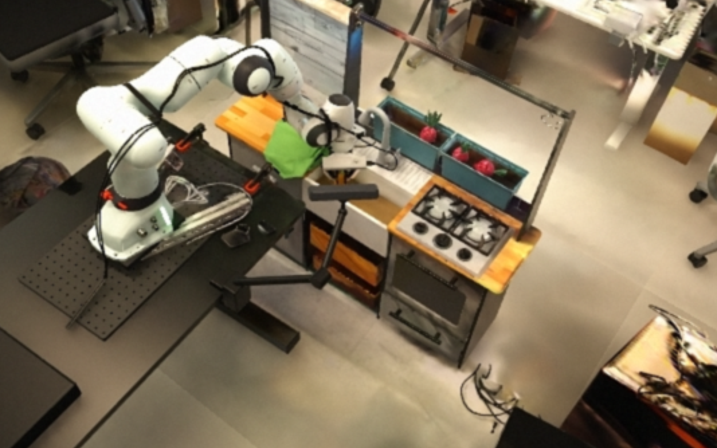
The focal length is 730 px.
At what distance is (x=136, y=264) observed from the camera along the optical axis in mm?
1930

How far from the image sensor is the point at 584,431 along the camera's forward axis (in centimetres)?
233.0

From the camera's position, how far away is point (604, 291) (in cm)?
281.4

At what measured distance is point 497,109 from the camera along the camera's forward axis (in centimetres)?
341.5

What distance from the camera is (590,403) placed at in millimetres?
2207

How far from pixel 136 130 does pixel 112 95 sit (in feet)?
0.399

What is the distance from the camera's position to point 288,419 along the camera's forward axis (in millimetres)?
2447

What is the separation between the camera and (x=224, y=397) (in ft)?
8.147

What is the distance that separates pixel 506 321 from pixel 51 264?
62.63 inches

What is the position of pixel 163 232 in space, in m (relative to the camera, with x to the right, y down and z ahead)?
(-0.514, 0.023, 1.933)

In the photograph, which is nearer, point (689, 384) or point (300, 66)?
point (689, 384)

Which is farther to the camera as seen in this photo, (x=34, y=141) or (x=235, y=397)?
(x=34, y=141)

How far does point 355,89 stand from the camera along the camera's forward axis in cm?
232.2

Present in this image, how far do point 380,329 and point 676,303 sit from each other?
1.167 meters

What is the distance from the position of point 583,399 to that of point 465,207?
2.270 ft

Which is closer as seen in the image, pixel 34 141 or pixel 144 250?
pixel 144 250

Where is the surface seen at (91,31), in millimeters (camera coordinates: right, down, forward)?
(-1017, -737, 2802)
